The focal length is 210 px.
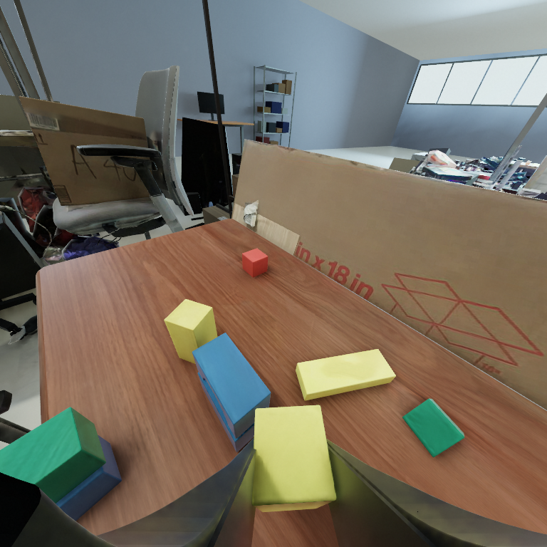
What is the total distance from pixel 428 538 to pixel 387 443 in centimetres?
17.7

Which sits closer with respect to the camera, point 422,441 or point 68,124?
point 422,441

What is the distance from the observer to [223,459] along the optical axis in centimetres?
15.2

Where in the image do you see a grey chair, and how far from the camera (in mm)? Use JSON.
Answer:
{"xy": [160, 121], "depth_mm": 1036}

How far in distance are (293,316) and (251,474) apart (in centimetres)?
20.0

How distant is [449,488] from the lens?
148 millimetres

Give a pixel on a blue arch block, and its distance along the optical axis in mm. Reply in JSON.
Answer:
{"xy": [219, 374], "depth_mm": 143}

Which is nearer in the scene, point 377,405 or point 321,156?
point 377,405

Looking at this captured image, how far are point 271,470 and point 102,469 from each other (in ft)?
0.401

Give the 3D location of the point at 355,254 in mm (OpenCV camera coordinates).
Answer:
(127, -29, 322)

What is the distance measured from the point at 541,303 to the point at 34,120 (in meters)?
1.342

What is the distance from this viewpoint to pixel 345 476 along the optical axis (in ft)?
0.209

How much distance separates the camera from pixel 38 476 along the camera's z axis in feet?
0.324

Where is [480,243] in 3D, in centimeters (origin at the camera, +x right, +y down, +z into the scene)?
(22.3, -3.3, 22.2)

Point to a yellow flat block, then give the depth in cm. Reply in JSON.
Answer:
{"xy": [317, 380], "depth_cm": 18.7}

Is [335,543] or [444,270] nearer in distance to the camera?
[335,543]

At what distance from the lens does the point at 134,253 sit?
1.159 feet

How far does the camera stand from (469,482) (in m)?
0.151

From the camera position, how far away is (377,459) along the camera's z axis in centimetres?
15.8

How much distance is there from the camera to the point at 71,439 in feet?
0.361
